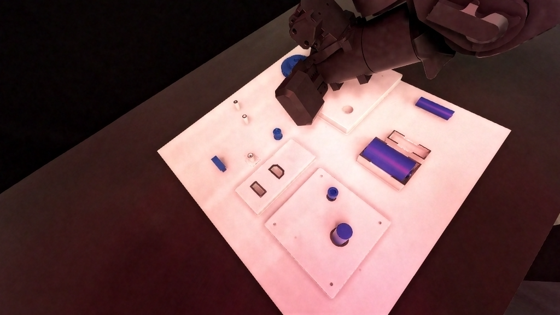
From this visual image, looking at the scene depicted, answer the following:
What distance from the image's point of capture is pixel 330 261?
232 mm

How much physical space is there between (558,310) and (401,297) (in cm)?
39.7

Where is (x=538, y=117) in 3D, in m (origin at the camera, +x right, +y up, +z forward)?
(0.379, 0.059, 0.300)

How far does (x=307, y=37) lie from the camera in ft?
0.731

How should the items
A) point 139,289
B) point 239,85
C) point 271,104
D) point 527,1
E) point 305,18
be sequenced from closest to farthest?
1. point 527,1
2. point 305,18
3. point 139,289
4. point 271,104
5. point 239,85

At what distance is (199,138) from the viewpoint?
1.158 feet

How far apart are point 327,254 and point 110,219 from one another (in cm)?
31.8

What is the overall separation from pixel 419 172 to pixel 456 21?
18.6 centimetres

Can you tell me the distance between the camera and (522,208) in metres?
0.246

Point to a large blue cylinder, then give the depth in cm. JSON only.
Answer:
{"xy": [378, 151], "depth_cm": 26.4}

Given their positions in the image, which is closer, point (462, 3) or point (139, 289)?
point (462, 3)

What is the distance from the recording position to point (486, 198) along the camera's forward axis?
25.6 cm

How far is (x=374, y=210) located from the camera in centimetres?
25.2

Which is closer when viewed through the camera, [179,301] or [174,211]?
[179,301]

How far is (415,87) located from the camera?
13.98 inches

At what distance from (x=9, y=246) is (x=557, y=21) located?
64.8 cm

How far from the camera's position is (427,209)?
25.3cm

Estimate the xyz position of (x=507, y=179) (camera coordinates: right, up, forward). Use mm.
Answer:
(293, -29, 264)
